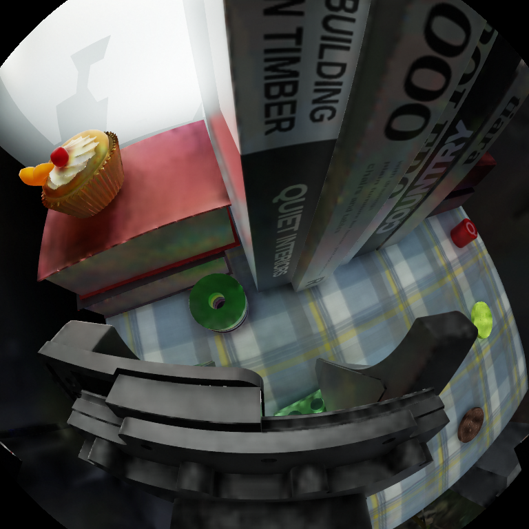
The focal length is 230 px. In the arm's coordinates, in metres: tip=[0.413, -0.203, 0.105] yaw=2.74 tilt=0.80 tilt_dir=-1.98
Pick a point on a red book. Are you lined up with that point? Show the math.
Red book: pixel (180, 173)
Where the gripper would land, going straight down: (265, 363)
Gap right in the picture ≈ -0.051 m
Gap up in the picture ≈ 0.116 m
Picture right, in the arm's axes = (cos(yaw), sin(yaw)) = (cos(2.74), sin(2.74)) = (-0.920, 0.391)
Picture up, in the arm's axes = (-sin(yaw), cos(yaw)) = (-0.391, -0.920)
Move = gap right × picture right + gap up × picture up = -0.051 × (-0.920, 0.391) + 0.116 × (-0.391, -0.920) = (0.002, -0.127) m
Target = tip + move = (0.413, -0.203) + (0.002, -0.127) = (0.415, -0.330) m
Length of the move = √(0.002² + (-0.127)²) = 0.127 m
Lined up (within 0.02 m)? 0.127 ≥ 0.02, so no
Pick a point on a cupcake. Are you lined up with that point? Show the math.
Cupcake: pixel (92, 158)
Where the gripper would land, going straight down: (265, 363)
Gap right in the picture ≈ -0.096 m
Gap up in the picture ≈ 0.106 m
Picture right, in the arm's axes = (cos(yaw), sin(yaw)) = (cos(2.74), sin(2.74)) = (-0.920, 0.391)
Picture up, in the arm's axes = (-sin(yaw), cos(yaw)) = (-0.391, -0.920)
Move = gap right × picture right + gap up × picture up = -0.096 × (-0.920, 0.391) + 0.106 × (-0.391, -0.920) = (0.047, -0.135) m
Target = tip + move = (0.413, -0.203) + (0.047, -0.135) = (0.460, -0.338) m
Length of the move = √(0.047² + (-0.135)²) = 0.143 m
Lined up (within 0.02 m)? 0.143 ≥ 0.02, so no
